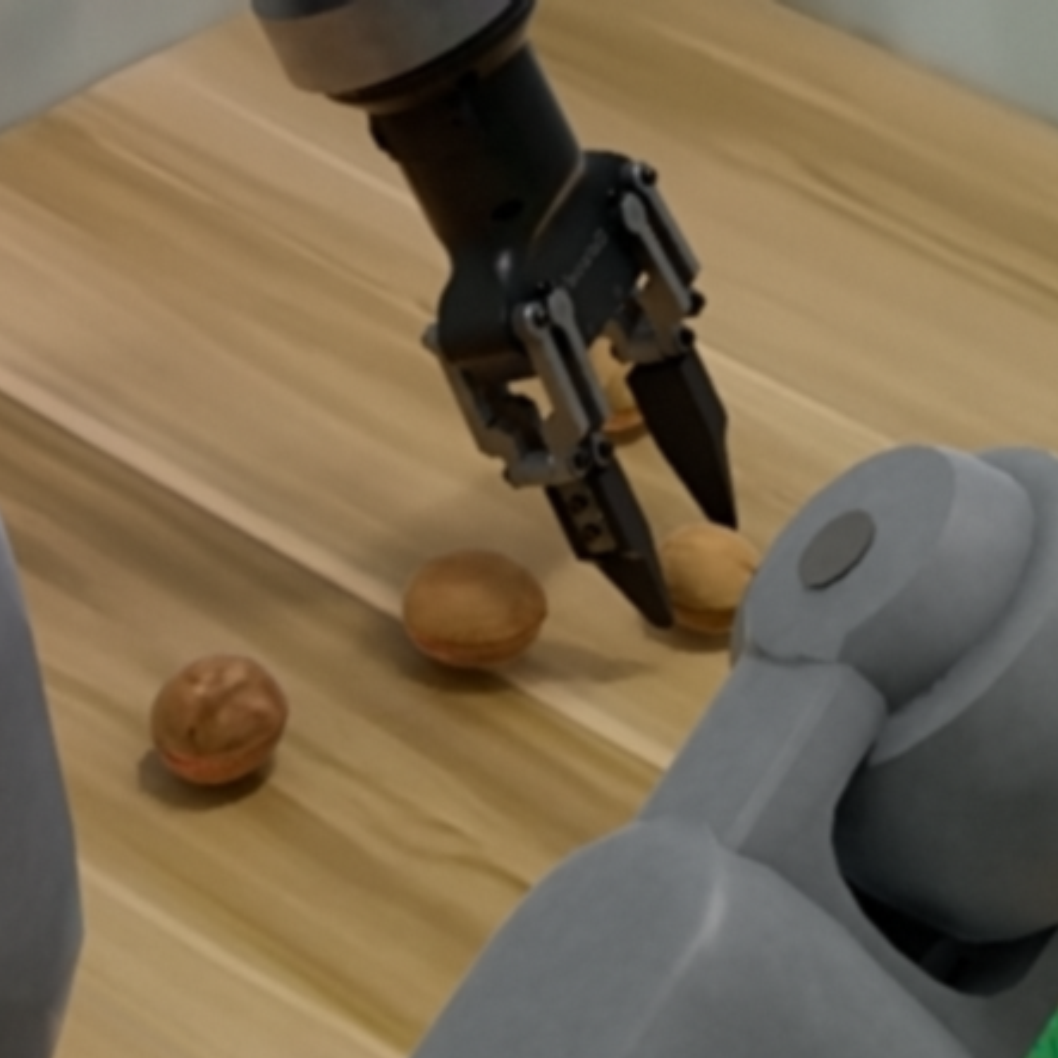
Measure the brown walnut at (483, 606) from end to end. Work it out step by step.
True span ~ 4.3 cm
Opposite edges: (401, 606), (546, 606)
Span in pixels = 546 - 401 = 145 px
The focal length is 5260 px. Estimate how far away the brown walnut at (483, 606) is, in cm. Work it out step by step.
Depth = focal length * true span / span in pixels = 5260 * 4.3 / 145 = 156.0 cm
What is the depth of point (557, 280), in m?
1.497
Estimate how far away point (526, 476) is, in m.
1.503
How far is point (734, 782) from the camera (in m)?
1.001
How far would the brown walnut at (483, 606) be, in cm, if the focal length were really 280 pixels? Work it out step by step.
Depth = focal length * true span / span in pixels = 280 * 4.3 / 145 = 8.3 cm
